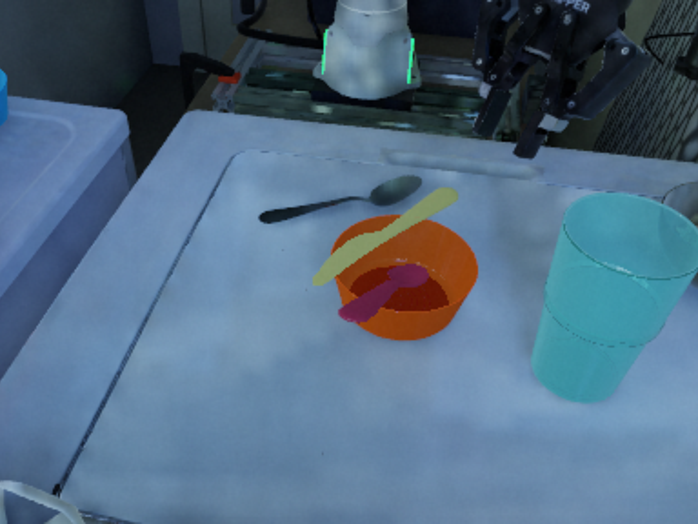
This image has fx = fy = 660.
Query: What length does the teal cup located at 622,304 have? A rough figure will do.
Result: 15 cm
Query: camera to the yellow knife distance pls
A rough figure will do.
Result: 56 cm
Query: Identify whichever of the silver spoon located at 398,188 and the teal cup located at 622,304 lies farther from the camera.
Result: the silver spoon
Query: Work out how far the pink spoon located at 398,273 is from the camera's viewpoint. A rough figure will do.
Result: 58 cm
